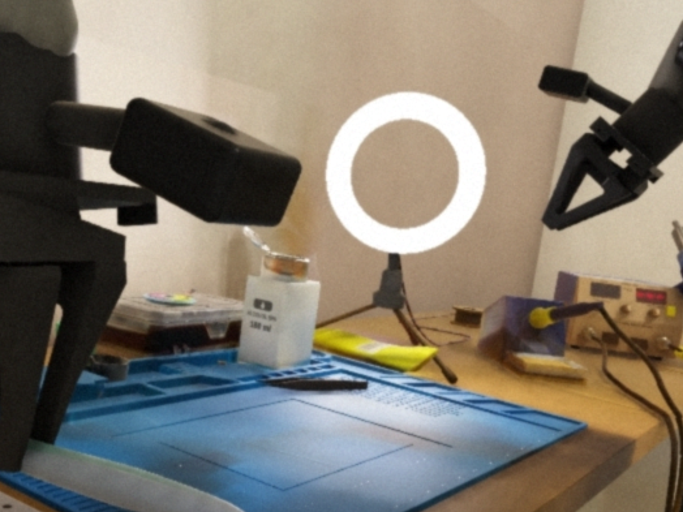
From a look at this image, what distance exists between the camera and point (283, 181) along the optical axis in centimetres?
24.3

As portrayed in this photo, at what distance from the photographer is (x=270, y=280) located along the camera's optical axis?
717 mm

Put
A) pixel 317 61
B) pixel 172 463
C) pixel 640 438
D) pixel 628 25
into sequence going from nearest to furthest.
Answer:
pixel 172 463
pixel 640 438
pixel 317 61
pixel 628 25

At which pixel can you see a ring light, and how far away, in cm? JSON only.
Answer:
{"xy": [472, 155], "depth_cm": 82.8}

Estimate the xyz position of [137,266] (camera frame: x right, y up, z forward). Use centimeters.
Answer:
(-20.7, -1.1, 80.0)

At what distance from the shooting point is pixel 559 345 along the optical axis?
0.948m

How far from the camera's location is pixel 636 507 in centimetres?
169.9

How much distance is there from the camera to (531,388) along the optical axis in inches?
32.19

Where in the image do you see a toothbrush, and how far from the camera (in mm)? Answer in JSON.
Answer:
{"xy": [110, 486], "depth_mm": 252}

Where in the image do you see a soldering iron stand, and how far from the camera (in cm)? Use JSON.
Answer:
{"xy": [519, 336], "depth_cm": 94.3}

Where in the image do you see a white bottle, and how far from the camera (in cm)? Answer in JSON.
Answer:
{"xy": [290, 328], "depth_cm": 71.7}

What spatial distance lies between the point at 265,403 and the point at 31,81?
385 mm

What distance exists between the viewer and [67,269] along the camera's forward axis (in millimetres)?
277

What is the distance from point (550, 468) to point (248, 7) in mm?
591

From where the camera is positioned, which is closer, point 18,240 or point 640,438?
point 18,240

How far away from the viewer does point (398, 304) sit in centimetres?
86.1

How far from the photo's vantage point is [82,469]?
25.7 centimetres

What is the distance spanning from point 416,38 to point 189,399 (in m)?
0.790

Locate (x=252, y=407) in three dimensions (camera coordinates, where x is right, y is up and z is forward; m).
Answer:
(-0.067, -0.113, 0.587)

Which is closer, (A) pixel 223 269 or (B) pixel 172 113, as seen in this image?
(B) pixel 172 113
